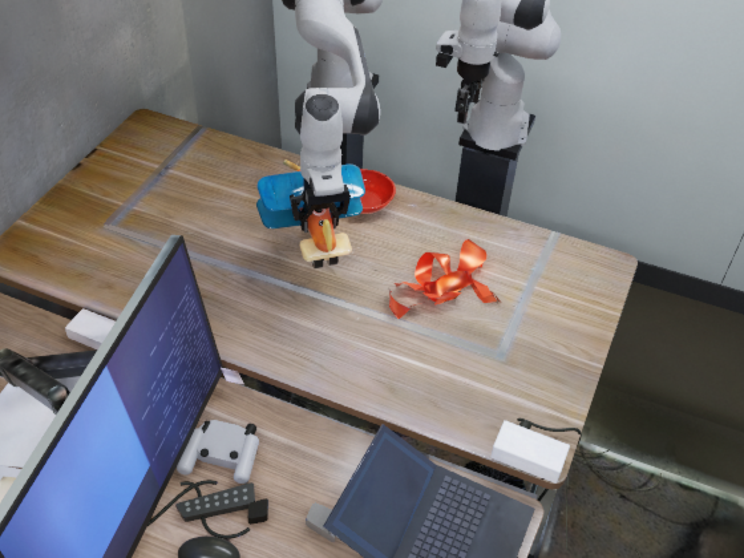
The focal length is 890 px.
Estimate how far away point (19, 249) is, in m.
2.194
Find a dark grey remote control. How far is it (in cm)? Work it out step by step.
Pixel: (230, 498)
Edge pixels: (180, 514), (254, 494)
Size in the image = √((254 − 180)² + (514 − 494)²) = 77 px
True size ≈ 14.7 cm
Depth = focal length × true size ÷ size in the image = 890 × 14.7 ÷ 77 = 169.9 cm
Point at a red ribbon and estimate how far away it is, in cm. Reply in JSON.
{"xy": [468, 263], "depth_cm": 216.9}
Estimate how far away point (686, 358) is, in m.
3.142
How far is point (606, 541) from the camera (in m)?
2.630
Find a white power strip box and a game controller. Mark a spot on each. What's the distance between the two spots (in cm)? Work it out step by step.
White power strip box: pixel (524, 455), depth ≈ 175.5 cm
Game controller: pixel (221, 449), depth ≈ 181.1 cm
Gap in the image plane ≈ 60.8 cm
Depth gap = 181.1 − 175.5 = 5.6 cm
Straight-line distance = √(gap in the image plane² + depth gap²) = √(60.8² + 5.6²) = 61.1 cm
